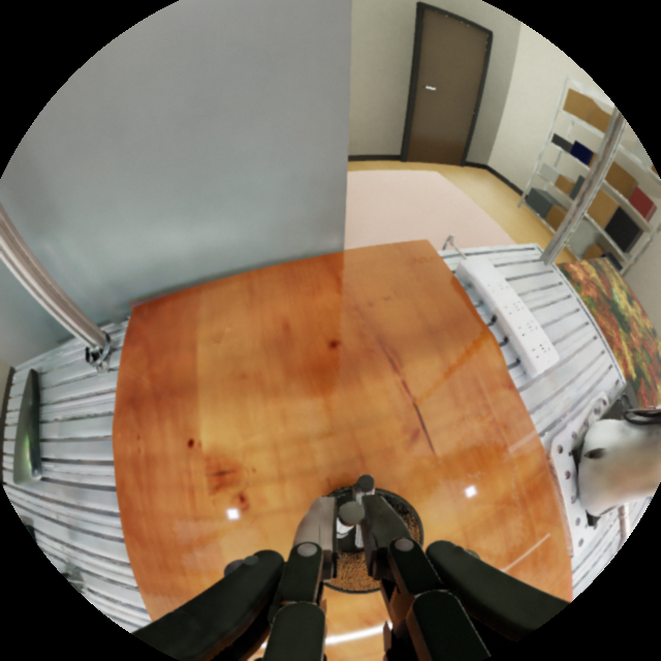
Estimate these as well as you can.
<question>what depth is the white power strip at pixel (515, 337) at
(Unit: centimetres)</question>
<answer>The white power strip at pixel (515, 337) sits about 30.9 cm away.</answer>
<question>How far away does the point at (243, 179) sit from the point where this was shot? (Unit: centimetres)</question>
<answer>Around 27.3 cm.</answer>
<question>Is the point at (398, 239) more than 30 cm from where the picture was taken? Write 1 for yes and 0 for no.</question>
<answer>1</answer>
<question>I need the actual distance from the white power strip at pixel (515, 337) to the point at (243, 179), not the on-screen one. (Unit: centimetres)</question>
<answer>Around 44.9 cm, point to point.</answer>
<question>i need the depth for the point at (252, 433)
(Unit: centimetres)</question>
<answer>27.2 cm or so.</answer>
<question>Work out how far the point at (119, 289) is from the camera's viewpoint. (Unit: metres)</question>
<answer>Roughly 0.333 m.</answer>
